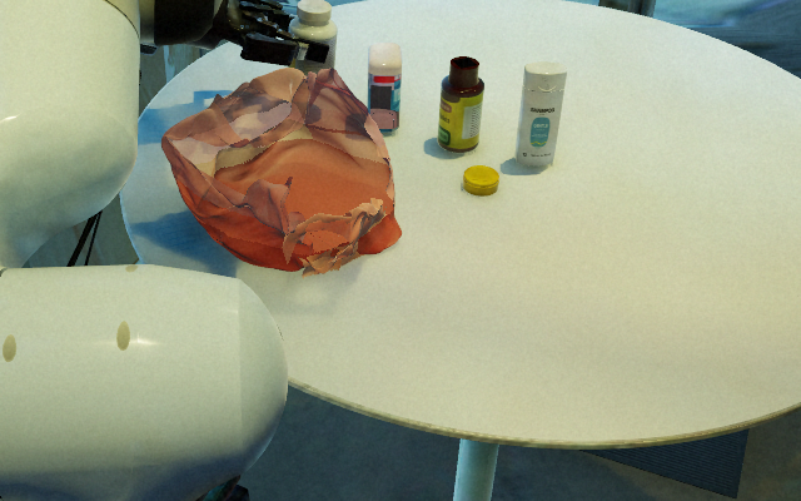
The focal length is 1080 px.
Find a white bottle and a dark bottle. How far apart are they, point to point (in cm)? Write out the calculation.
White bottle: pixel (537, 133), depth ≈ 121.8 cm
Dark bottle: pixel (459, 93), depth ≈ 121.1 cm
Offset across the image ≈ 9.8 cm
Depth offset = 121.8 - 121.1 = 0.7 cm
Total distance = √(offset across the image² + depth offset²) = √(9.8² + 0.7²) = 9.8 cm
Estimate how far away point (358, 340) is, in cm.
99.4
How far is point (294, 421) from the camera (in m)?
2.343
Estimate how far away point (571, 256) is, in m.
1.111
